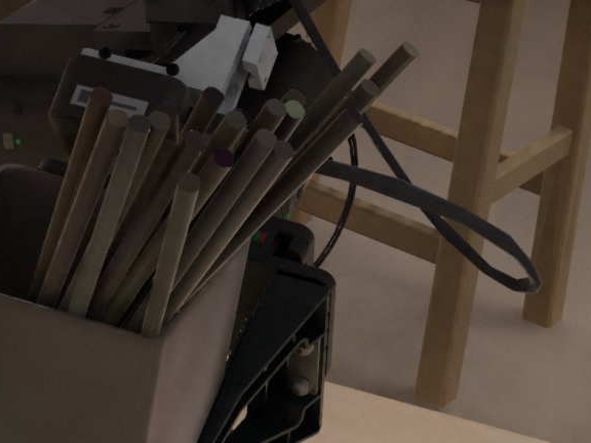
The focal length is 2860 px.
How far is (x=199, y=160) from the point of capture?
32.14 inches

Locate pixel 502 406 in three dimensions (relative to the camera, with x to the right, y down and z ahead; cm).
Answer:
(19.2, 17.2, 266.8)

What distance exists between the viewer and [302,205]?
8.767 feet

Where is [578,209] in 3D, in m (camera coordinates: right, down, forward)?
(0.275, -0.011, 2.790)

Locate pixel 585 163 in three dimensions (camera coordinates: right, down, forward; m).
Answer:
(0.280, -0.056, 2.767)

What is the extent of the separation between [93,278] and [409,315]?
1981 mm

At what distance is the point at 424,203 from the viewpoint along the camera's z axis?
36.58 inches

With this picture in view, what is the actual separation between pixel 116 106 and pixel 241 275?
0.07 metres

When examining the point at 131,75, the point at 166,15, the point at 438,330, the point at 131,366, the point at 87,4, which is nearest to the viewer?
the point at 131,366

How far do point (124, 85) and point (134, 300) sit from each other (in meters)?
0.08

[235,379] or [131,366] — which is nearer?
[131,366]

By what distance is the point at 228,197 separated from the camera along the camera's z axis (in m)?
0.80

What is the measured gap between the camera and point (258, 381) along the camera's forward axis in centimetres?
94.5

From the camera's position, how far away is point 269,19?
3.406ft

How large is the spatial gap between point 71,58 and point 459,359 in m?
1.73

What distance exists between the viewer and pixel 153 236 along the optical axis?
0.85 m

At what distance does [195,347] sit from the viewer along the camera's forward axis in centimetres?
88.8

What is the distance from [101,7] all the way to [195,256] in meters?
0.27

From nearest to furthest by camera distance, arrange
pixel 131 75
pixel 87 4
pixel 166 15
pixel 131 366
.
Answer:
1. pixel 131 366
2. pixel 131 75
3. pixel 166 15
4. pixel 87 4

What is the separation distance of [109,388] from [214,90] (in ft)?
0.34

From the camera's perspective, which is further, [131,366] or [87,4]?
[87,4]

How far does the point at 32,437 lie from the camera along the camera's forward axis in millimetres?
871

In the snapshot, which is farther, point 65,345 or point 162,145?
point 65,345
